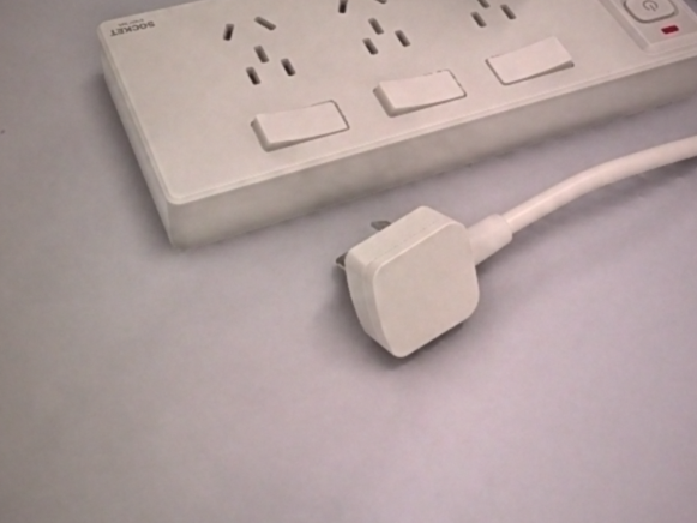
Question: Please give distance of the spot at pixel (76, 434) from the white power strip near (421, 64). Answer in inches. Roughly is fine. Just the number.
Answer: 7

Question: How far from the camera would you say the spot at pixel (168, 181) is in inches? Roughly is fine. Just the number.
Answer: 10

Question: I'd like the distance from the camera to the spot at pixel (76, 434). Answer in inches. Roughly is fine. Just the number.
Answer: 10

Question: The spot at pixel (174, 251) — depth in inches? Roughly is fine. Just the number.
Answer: 11

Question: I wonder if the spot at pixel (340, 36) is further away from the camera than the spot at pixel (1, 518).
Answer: yep

